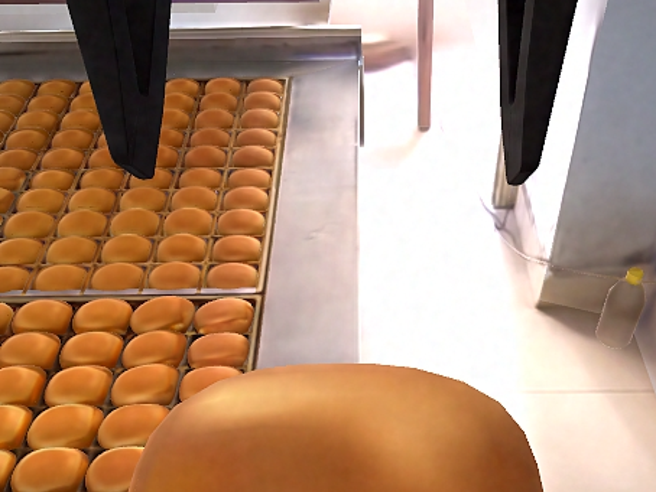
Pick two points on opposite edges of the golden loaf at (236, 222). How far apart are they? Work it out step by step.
Real size ≈ 5.9 cm
Opposite edges: (216, 222), (264, 222)
Size in pixels = 264 − 216 = 48 px
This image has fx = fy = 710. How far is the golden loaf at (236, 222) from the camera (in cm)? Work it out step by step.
Distance = focal length × real size ÷ size in pixels = 710 × 5.9 ÷ 48 = 87.3 cm
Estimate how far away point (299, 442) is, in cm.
9.0
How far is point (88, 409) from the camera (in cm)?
67.1
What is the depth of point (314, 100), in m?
1.09
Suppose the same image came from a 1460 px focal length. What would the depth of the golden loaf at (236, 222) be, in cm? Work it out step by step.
Distance = focal length × real size ÷ size in pixels = 1460 × 5.9 ÷ 48 = 179.5 cm
